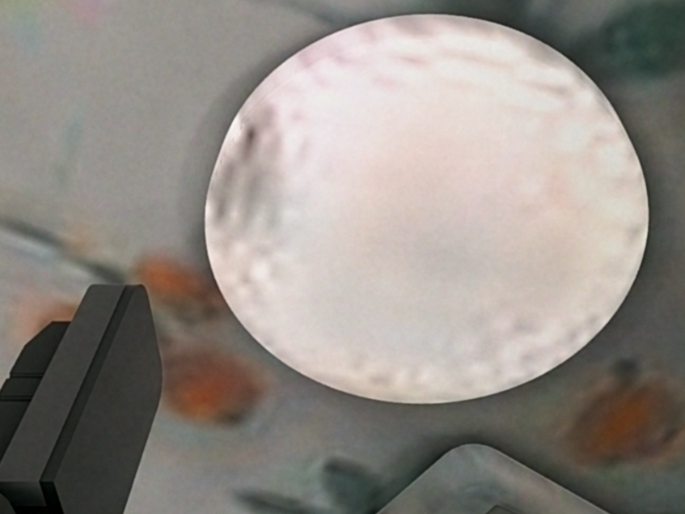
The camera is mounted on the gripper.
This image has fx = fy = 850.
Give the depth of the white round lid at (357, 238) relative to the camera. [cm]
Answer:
14.6 centimeters
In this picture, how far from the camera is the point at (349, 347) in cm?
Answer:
16.1 centimeters
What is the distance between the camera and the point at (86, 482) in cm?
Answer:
10.4 centimeters
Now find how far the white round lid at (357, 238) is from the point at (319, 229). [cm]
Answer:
0.7 centimeters
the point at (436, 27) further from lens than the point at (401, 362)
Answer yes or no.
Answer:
no
